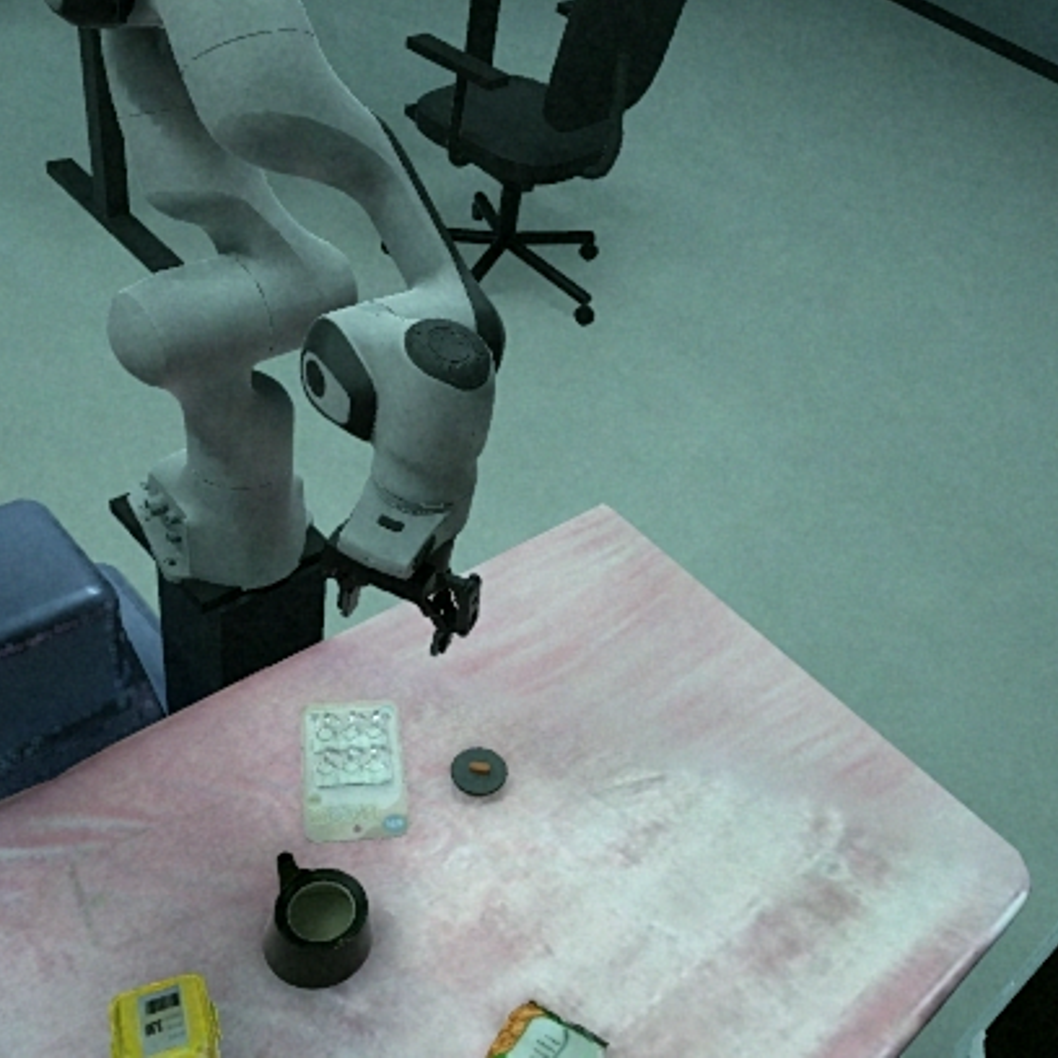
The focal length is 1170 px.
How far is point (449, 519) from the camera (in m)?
0.974
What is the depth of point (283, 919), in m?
1.019
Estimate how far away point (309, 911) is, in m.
1.082
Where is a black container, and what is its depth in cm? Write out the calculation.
Pixel: (320, 919)
Edges: (269, 915), (373, 934)
Size in pixels = √((373 - 269)² + (934 - 915)²) = 106 px
Physical size ≈ 9.1 cm
Depth = focal length × physical size / size in pixels = 1170 × 9.1 / 106 = 100.4 cm
